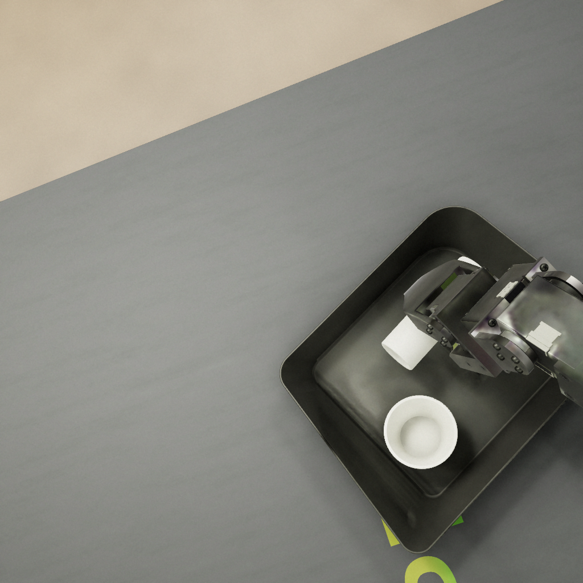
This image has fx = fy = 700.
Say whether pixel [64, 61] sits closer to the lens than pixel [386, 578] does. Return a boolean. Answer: False
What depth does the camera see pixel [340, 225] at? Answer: 0.421 meters.
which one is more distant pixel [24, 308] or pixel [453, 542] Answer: Pixel [24, 308].
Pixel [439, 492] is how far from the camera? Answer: 0.362 meters.
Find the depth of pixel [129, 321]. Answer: 0.426 meters.
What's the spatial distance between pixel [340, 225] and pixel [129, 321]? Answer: 0.142 meters.
